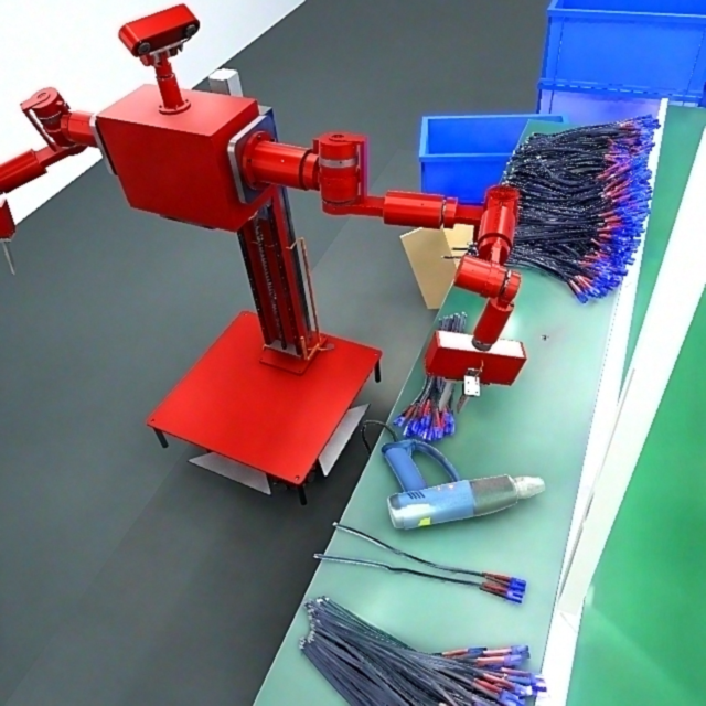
Query: Tell me the distance between the camera and the spot at (70, 601). I need it in feet. A rough figure will do.
Result: Estimated at 6 feet.
Query: The blue heat gun seen at (452, 501) is how far from the camera? I need it in feet. A rough figure will do.
Result: Close to 3 feet.
Query: how far apart the spot at (244, 191) and the spot at (566, 444)
I need it in feet. A rough figure will do.
Result: Looks like 3 feet.
Query: Does the spot at (614, 524) sit beyond the 5.2 feet mark from the camera? (Y/N)
Result: N
Query: How far do you reckon the spot at (301, 521) is from the spot at (632, 682)? I need it in feet. A rough figure will do.
Result: They're about 4 feet apart.
Query: Estimate the distance that separates the blue heat gun seen at (452, 501) and the spot at (614, 524). I need it in feet. A rough figure will do.
Result: Approximately 1 foot.
Query: Is the separation between the spot at (244, 191) and the camera under 7 feet? (Y/N)
Result: Y
